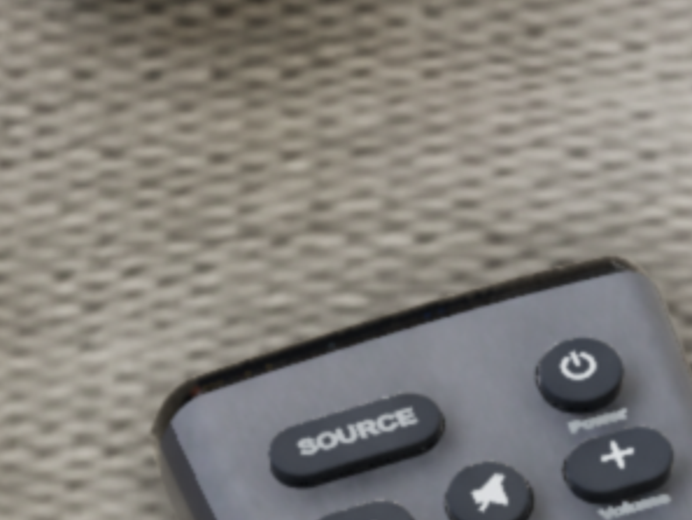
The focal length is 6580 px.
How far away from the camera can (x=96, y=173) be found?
0.682 m

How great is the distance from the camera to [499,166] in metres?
0.680

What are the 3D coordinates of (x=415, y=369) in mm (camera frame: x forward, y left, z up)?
(637, -7, -11)

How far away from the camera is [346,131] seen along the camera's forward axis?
0.684 metres

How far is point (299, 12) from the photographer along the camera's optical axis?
0.693 meters

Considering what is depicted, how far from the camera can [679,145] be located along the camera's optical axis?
2.236ft

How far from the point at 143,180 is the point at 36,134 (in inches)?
0.51

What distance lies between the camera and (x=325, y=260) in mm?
672

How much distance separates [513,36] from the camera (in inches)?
27.23

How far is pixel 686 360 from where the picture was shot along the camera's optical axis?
2.107 ft

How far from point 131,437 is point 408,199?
0.041 metres

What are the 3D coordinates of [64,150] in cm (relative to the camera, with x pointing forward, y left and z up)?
(68.4, 2.9, 1.1)

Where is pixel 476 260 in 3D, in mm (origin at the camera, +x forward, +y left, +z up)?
(671, -13, 0)

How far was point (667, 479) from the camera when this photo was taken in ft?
2.058
